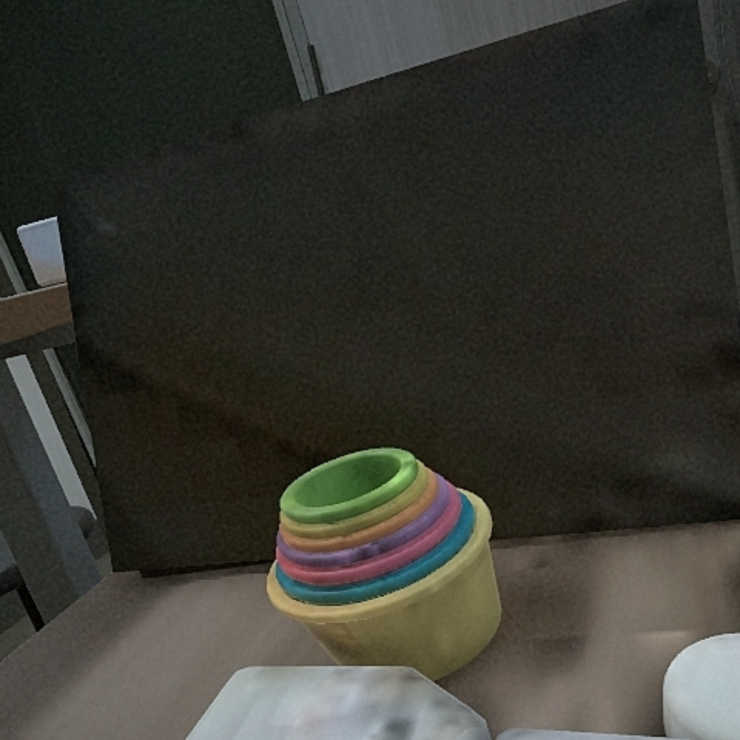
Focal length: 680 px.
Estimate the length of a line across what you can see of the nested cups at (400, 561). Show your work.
True size ≈ 8.2 cm
Edges: (277, 541), (496, 578)
Apparent size = sqrt((496 - 277)^2 + (578 - 541)^2) = 222 px
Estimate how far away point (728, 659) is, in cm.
19.3
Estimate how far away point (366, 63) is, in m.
1.623
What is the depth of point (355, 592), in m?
0.222
